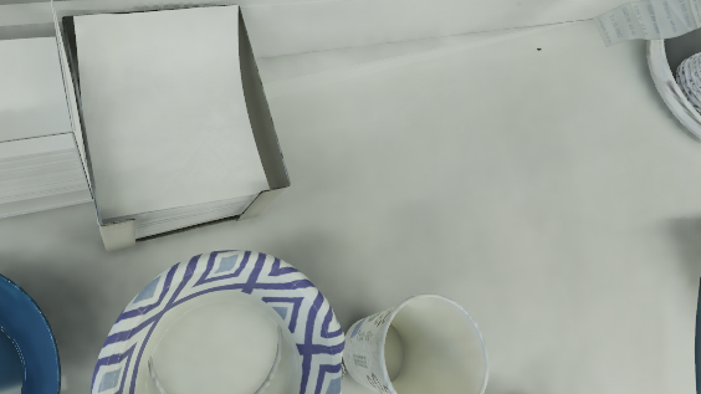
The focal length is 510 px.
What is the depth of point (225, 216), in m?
0.468
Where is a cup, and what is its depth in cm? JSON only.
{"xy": [398, 344], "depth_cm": 47.7}
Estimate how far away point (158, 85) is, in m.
0.407
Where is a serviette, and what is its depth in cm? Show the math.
Position in the image: (134, 86)
Opposite edges: (153, 11), (185, 206)
Size in pixels = sqrt((185 - 153)^2 + (206 - 11)^2) = 198 px
True size: about 15.1 cm
Depth = focal length * true size / size in pixels = 510 * 15.1 / 198 = 38.9 cm
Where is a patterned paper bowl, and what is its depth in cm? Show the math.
Position in the image: (200, 317)
Opposite edges: (104, 341), (345, 341)
Size in pixels = 345 - 104 = 241 px
True size: about 14.3 cm
Depth = focal length * true size / size in pixels = 510 * 14.3 / 241 = 30.3 cm
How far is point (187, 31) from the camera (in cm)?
40.8
